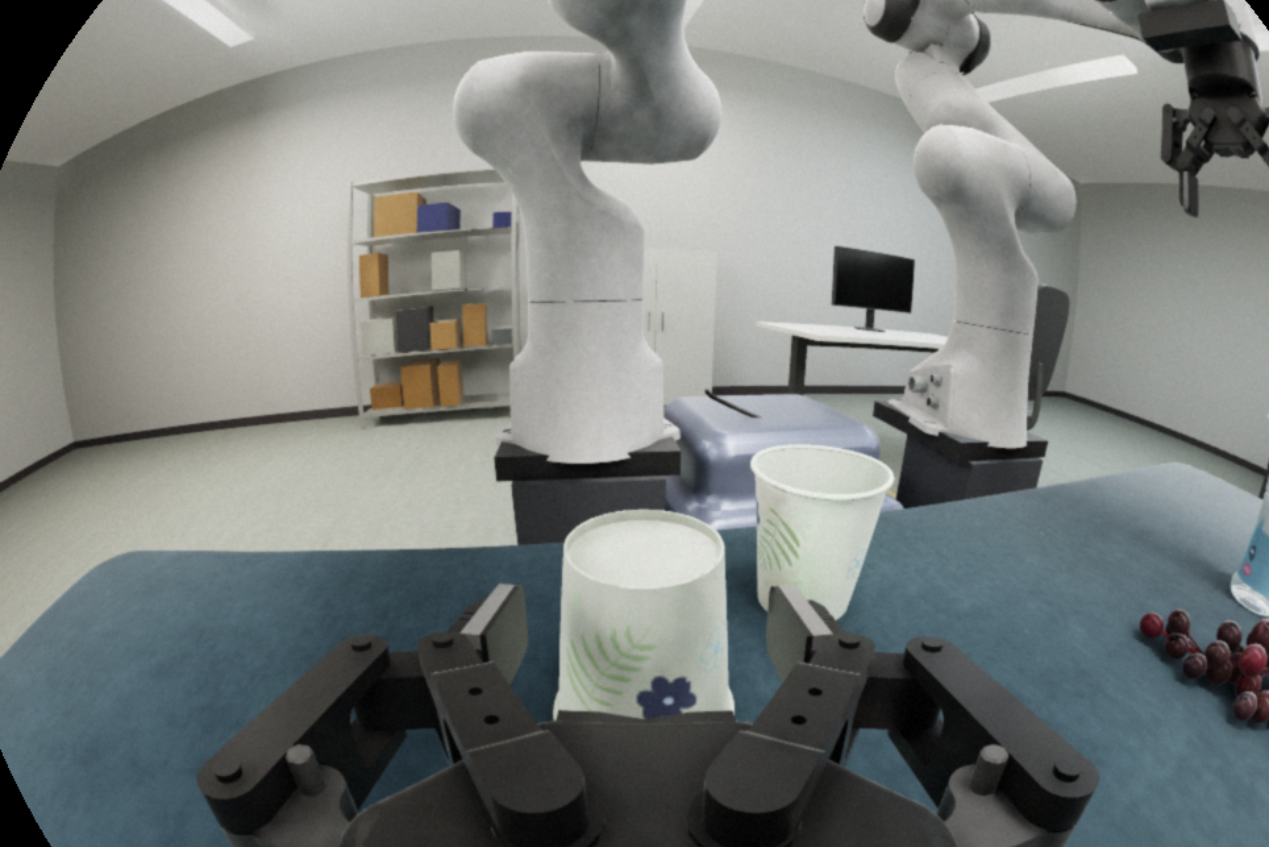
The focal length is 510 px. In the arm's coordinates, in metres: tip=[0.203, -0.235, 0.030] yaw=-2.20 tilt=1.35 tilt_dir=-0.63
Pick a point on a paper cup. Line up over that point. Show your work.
Paper cup: pixel (822, 503)
Going straight down, the gripper lands at: (648, 761)
Gap right in the picture ≈ 0.079 m
Gap up in the picture ≈ 0.076 m
Picture right, in the arm's axes = (cos(yaw), sin(yaw)) = (cos(-2.20), sin(-2.20)) = (-0.589, -0.808)
Picture up, in the arm's axes = (-sin(yaw), cos(yaw)) = (0.808, -0.589)
Move = gap right × picture right + gap up × picture up = 0.079 × (-0.589, -0.808) + 0.076 × (0.808, -0.589) = (0.015, -0.109) m
Goal = tip + move = (0.203, -0.235) + (0.015, -0.109) = (0.218, -0.344) m
Distance to move = √(0.015² + (-0.109)²) = 0.110 m
Lined up already (within 0.02 m)? 0.110 ≥ 0.02, so no
